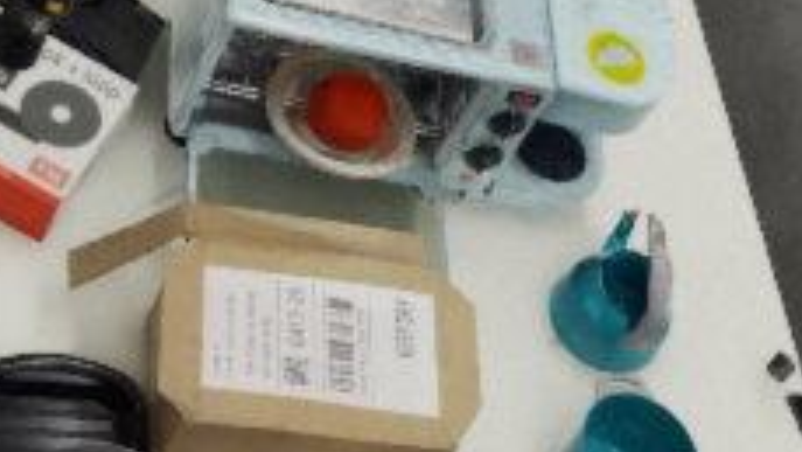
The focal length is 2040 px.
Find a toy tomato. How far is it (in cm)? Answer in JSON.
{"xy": [358, 99], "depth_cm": 187.4}
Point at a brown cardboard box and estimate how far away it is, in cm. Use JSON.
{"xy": [232, 324], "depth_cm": 166.4}
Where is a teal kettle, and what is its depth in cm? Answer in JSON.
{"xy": [600, 324], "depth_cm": 191.2}
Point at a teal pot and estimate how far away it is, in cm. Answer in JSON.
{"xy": [646, 450], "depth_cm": 187.7}
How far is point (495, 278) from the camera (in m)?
1.964
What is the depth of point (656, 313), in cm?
187.9
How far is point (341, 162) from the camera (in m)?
1.854
